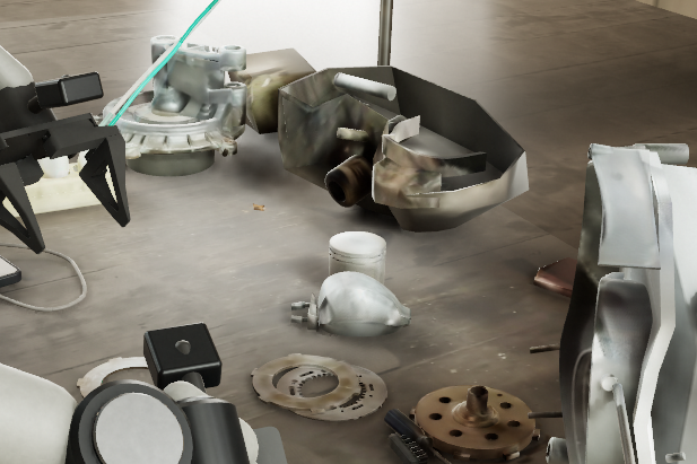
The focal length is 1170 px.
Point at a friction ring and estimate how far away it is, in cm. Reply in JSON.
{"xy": [349, 387], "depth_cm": 105.1}
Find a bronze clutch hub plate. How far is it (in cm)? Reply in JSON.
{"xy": [486, 423], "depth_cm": 99.1}
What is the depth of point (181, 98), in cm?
150.9
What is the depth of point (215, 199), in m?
1.455
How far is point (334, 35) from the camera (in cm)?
221.1
